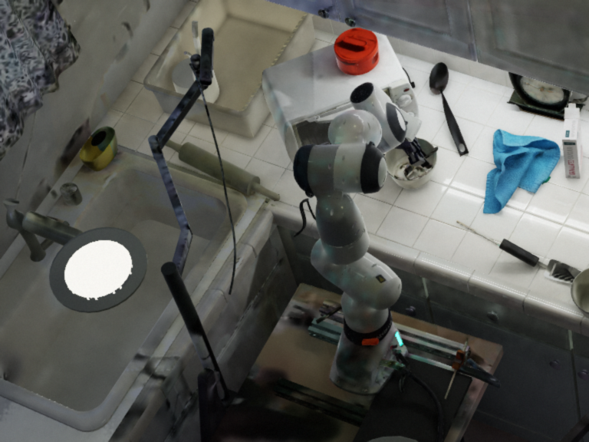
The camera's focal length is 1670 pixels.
How far is the red container at pixel (350, 51) from me, looking through this camera in m? Leave out the unit.
4.47
Q: distance between the blue cloth at pixel (532, 167) and the black serving spoon at pixel (441, 81) in m? Leave out the unit.
0.41
Is the rolling pin at pixel (195, 155) in excess of 7.7 metres from the lens? (yes/no)
No.
Tell me how far it is between point (365, 23) and the black handled utensil at pixel (565, 272). Answer in m. Leave out the unit.
0.81
What's the distance to the blue cloth at pixel (532, 167) from the camera position in m? Leave out the unit.
4.45
Tell me the distance between the rolling pin at pixel (195, 155) and point (3, 401). Answer in m. Leave out the unit.
0.86
Along the viewing direction, how far away is the black serving spoon at pixel (441, 81) in m? Leave out the unit.
4.68
